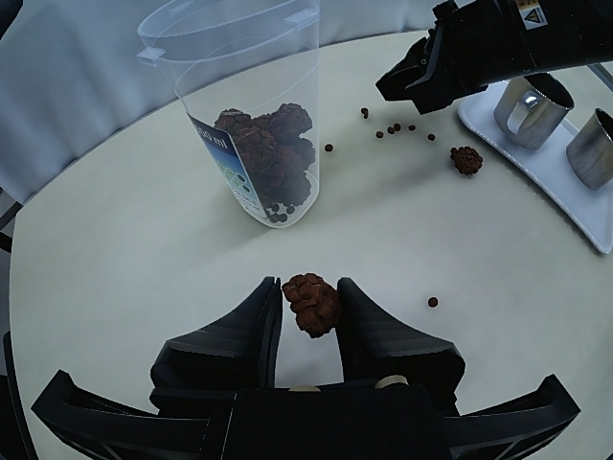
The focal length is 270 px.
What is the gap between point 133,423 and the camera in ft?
0.121

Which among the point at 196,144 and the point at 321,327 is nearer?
the point at 321,327

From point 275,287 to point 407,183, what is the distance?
0.175 meters

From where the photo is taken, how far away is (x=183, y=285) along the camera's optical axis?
207 mm

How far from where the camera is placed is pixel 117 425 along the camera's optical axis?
0.036 metres

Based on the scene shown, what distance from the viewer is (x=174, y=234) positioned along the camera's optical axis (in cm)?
22.7

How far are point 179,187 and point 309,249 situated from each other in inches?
5.75

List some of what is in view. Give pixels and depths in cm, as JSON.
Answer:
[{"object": "clear container", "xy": [260, 119], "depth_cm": 11.1}, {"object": "steel mug", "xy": [528, 105], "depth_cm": 18.2}]

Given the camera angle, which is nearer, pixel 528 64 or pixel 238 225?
pixel 528 64

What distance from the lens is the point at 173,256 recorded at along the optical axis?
0.218 metres

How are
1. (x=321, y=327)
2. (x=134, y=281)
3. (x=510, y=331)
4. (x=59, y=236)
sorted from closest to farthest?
1. (x=321, y=327)
2. (x=510, y=331)
3. (x=134, y=281)
4. (x=59, y=236)

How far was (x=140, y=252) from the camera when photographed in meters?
0.222

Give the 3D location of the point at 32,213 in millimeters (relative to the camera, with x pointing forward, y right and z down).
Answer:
(261, -419, -26)

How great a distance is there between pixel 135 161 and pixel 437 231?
0.330 m

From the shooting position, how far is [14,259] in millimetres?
232

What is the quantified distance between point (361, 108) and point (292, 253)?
173 mm

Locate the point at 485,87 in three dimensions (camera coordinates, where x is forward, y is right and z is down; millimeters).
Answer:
(161, 141, -113)

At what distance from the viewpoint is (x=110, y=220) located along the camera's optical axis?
24.0 centimetres
